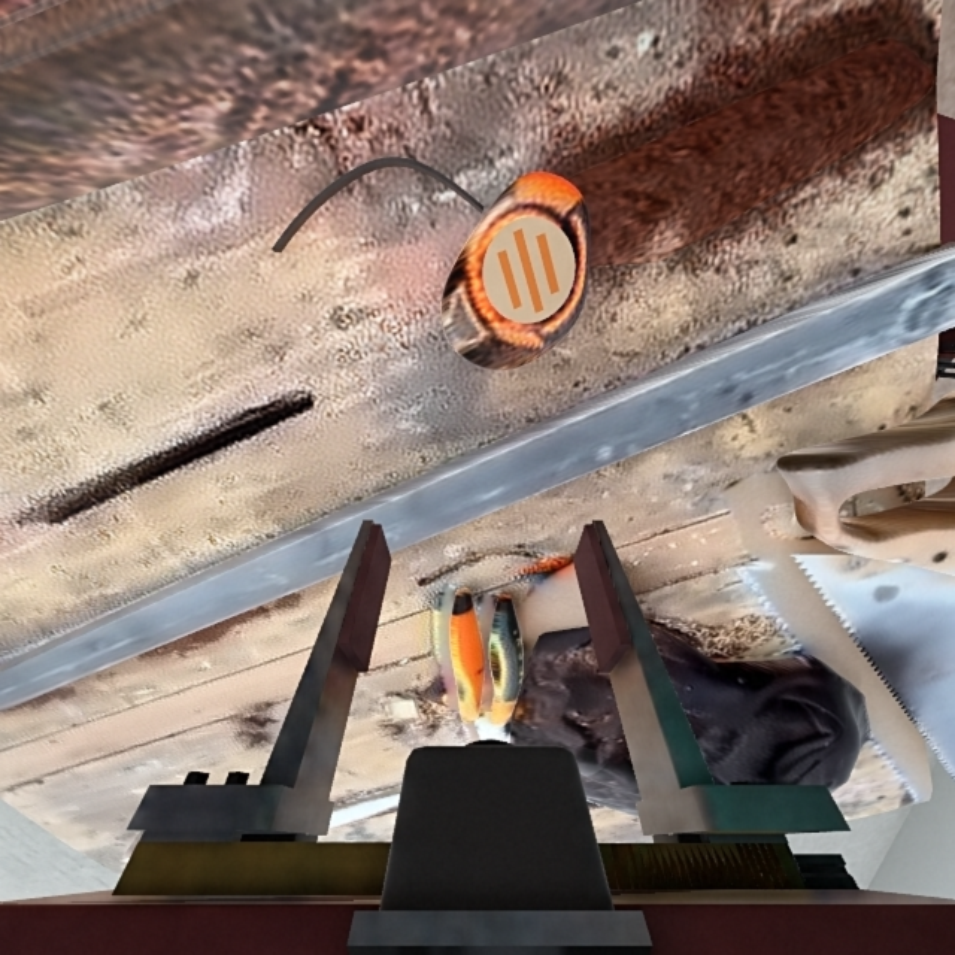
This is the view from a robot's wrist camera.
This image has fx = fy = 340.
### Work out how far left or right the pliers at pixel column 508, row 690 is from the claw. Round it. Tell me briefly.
My estimate is 2 cm right.

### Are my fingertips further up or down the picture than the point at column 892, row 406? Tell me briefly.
In the picture, the fingertips appear further down.

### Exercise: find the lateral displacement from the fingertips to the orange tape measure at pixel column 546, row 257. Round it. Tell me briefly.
Approximately 3 cm right.

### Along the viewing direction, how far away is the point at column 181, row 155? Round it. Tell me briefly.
About 17 cm.

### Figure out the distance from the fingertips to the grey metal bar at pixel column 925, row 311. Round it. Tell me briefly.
My estimate: 25 cm.

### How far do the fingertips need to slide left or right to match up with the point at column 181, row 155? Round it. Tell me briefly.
About 15 cm left.

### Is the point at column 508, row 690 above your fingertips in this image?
No.

